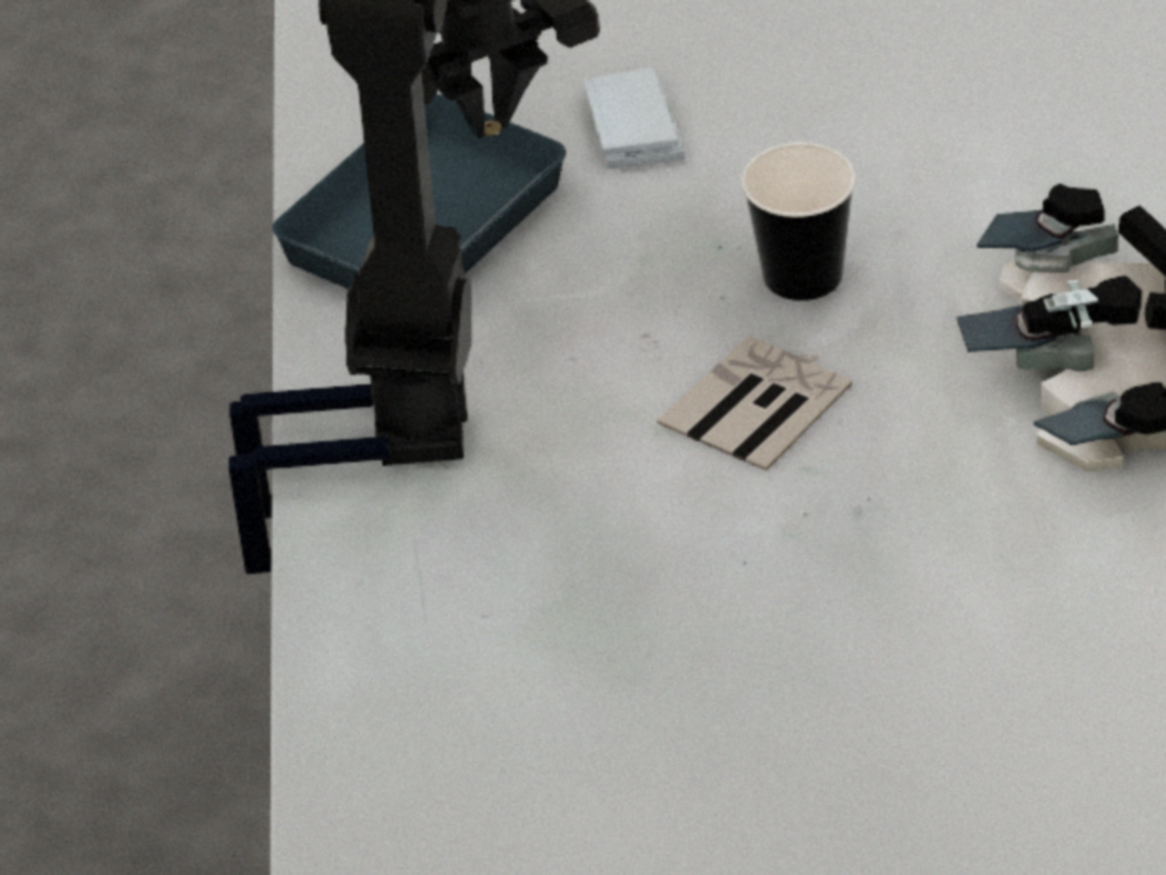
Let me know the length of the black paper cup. 0.12 metres
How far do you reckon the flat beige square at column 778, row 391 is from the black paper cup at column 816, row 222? 0.13 metres
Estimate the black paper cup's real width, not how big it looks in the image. 0.08 metres
